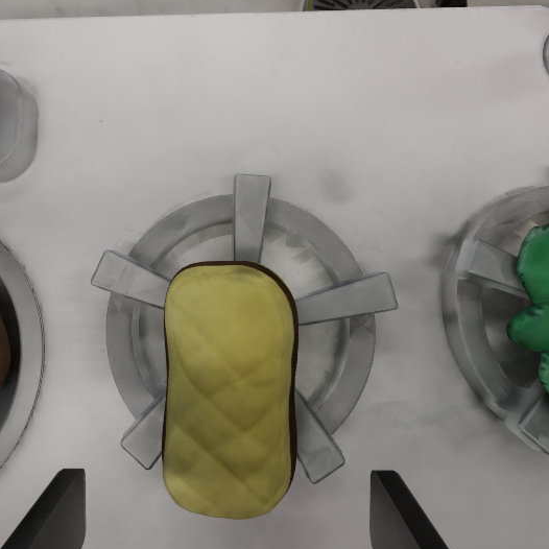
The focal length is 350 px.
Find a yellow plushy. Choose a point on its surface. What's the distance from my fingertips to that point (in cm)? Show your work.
Where the fingertips would meet: pixel (231, 478), depth ≈ 10.7 cm
Yellow plushy: pixel (208, 427), depth ≈ 11.4 cm
Forward = object depth - fingertip depth = 11.4 - 10.7 = 0.7 cm
Right of the fingertips ≈ -0.7 cm
Down from the fingertips ≈ -1.2 cm
Straight-line distance = √(forward² + right² + down²) = √(0.7² + (-0.7)² + (-1.2)²) = 1.6 cm
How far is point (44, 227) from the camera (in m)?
0.189
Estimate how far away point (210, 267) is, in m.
0.131
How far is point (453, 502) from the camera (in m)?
0.171
